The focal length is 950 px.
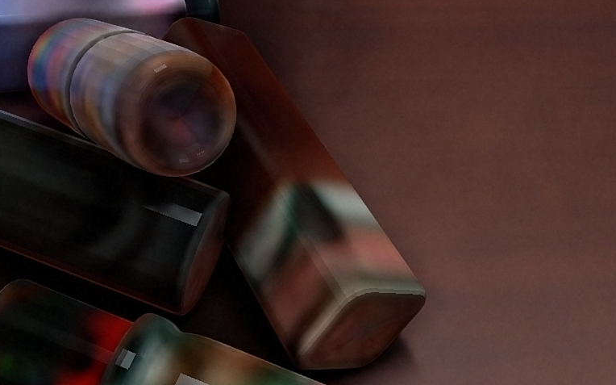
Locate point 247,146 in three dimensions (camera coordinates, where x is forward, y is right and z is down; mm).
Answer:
(166, -10, -8)

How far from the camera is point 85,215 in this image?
153 mm

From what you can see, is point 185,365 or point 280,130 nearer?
point 185,365

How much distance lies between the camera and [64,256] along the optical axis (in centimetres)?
15.7

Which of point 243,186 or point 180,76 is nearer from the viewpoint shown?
point 180,76

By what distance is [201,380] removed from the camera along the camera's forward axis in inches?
5.24

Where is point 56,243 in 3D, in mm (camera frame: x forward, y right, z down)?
(155, -41, 8)

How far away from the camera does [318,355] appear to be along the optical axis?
6.03 inches

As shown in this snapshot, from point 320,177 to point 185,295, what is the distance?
0.101 feet

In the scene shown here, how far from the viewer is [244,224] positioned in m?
0.16

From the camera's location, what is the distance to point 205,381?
13.3 centimetres

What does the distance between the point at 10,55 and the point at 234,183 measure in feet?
0.19

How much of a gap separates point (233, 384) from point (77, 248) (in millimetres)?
39

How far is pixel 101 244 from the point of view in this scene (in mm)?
153

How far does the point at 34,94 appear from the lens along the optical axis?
187 mm

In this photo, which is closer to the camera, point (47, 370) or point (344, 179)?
point (47, 370)
